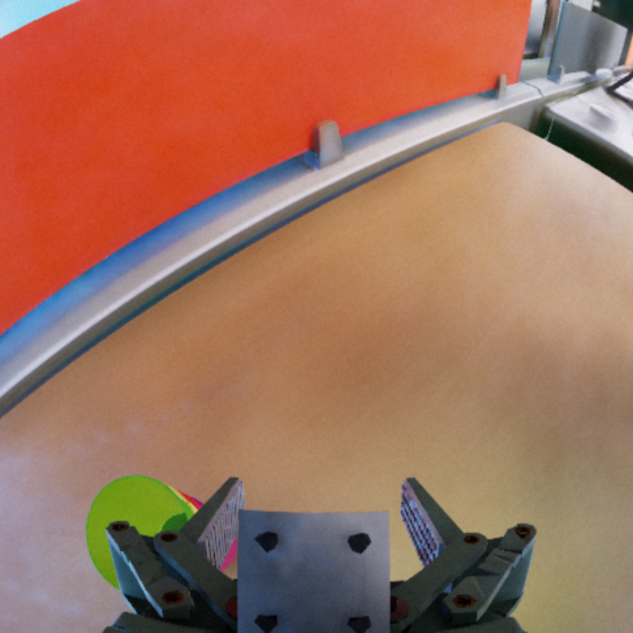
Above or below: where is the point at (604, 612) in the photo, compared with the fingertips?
Below.

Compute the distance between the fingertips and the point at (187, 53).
44.4 cm.

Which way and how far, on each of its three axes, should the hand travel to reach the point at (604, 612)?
Right by 28.6 cm, then down by 20.3 cm, then forward by 3.2 cm.

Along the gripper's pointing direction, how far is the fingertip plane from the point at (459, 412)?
17.1 cm.

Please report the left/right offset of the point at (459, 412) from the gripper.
Right by 14.2 cm.

